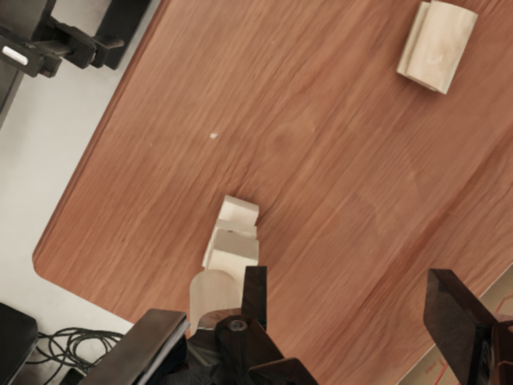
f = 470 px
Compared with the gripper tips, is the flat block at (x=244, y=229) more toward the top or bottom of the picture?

The flat block at (x=244, y=229) is closer to the top edge than the gripper tips.

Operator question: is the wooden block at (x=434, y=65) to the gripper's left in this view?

No.

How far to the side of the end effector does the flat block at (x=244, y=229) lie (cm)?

Something like 4.2 centimeters to the left.

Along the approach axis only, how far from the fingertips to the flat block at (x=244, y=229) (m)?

I'd say 0.147 meters.

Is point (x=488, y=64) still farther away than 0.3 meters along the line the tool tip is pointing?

No.

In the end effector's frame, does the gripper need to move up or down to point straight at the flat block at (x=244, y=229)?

Move down.

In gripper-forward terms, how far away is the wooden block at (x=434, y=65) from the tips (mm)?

About 159 millimeters along the axis.

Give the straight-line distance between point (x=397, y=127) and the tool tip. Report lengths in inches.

8.3 inches from the fingertips.

